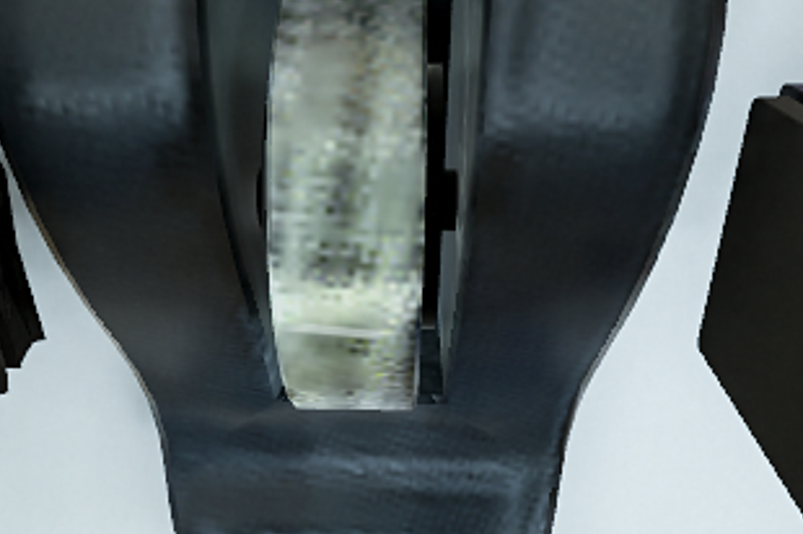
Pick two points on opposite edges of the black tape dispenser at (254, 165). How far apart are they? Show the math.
Real size ≈ 5.2 cm
Endpoints: (8, 165), (693, 165)
Size in pixels = 693 - 8 = 685 px
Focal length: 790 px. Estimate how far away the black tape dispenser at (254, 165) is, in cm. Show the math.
Depth = focal length × real size / size in pixels = 790 × 5.2 / 685 = 6.0 cm
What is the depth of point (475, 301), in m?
0.07
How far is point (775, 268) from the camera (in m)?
0.07
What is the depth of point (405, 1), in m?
0.06
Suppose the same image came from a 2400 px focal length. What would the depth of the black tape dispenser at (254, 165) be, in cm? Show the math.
Depth = focal length × real size / size in pixels = 2400 × 5.2 / 685 = 18.2 cm
